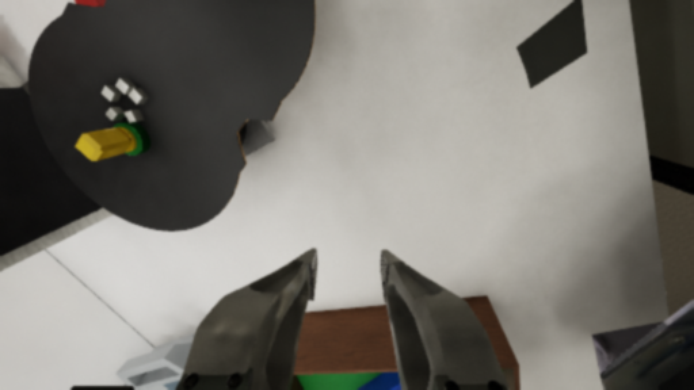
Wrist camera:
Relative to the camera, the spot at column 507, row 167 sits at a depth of 10.3 inches.
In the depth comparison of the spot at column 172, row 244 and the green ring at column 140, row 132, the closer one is the green ring at column 140, row 132.
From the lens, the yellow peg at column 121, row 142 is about 6.9 inches away.
